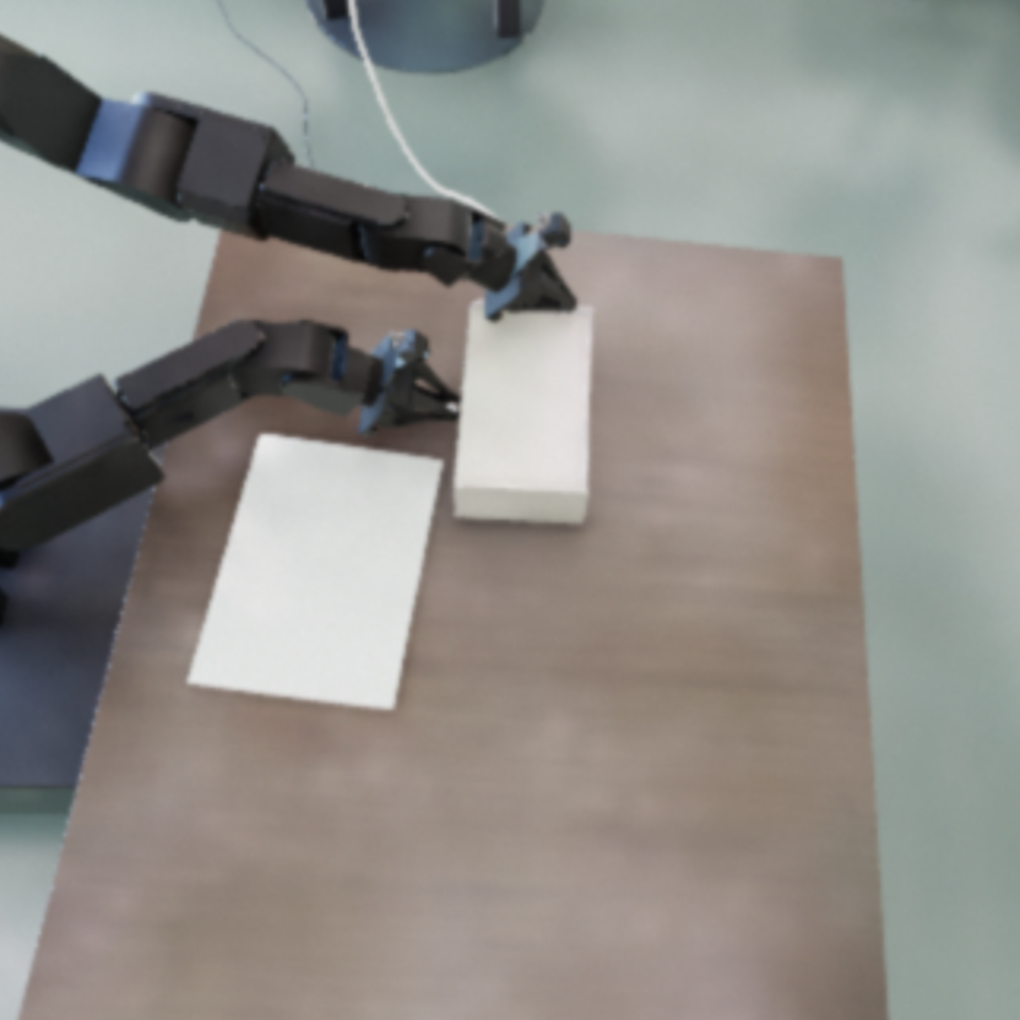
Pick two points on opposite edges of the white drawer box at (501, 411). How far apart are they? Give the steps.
Actual size ≈ 15.0 cm
Endpoints: (453, 410), (589, 413)
Size in the image = √((589 - 453)² + (413 - 410)²) = 136 px
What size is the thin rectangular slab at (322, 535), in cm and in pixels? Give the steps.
Actual size ≈ 29.4 cm
Endpoints: (290, 696), (341, 443)
Size in the image = √((341 - 290)² + (696 - 443)²) = 258 px
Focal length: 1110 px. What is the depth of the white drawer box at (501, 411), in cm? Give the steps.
Distance from the camera = focal length × actual size / size in the image = 1110 × 15.0 / 136 = 122.4 cm
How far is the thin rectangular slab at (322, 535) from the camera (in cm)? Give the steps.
Distance from the camera = focal length × actual size / size in the image = 1110 × 29.4 / 258 = 126.5 cm
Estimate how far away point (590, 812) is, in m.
1.118
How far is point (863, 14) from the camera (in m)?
2.781
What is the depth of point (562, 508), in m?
1.217
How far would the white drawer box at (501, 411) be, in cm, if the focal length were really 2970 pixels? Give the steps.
Distance from the camera = focal length × actual size / size in the image = 2970 × 15.0 / 136 = 327.6 cm
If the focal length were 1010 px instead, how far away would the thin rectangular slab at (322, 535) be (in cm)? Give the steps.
Distance from the camera = focal length × actual size / size in the image = 1010 × 29.4 / 258 = 115.1 cm
